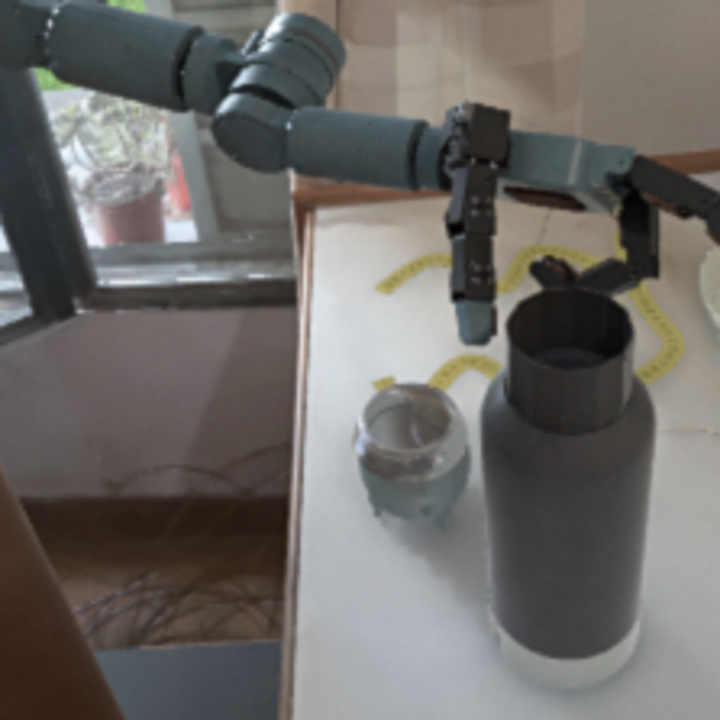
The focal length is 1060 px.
I'm trying to figure out if the dark grey thermos at (553, 605) or the potted plant at (127, 185) is closer to the camera. Which? Format: JSON
Answer:
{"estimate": "dark grey thermos"}
Where along the depth axis is the small round cup at (395, 427), counting from the camera? (in inches) Format: JSON
Answer:
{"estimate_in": 29.8}
How much distance separates the camera from pixel (424, 443)? (in inches) Format: JSON
Answer:
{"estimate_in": 29.3}
what is distance of pixel (531, 253) to the camera
(in inches) Format: JSON
Answer:
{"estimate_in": 38.2}
I need to know: is pixel (456, 463) over 50 inches from the camera? Format: JSON
Answer:
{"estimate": false}
Quick sanity check: pixel (217, 647) more than 20 inches out from the camera? Format: JSON
Answer:
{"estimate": true}
I'd like the distance from the camera to pixel (53, 695). (in inches) Format: JSON
Answer:
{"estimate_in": 30.8}
How far is pixel (627, 208) from where the picture was taken? (in inches) Format: JSON
Answer:
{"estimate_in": 25.2}
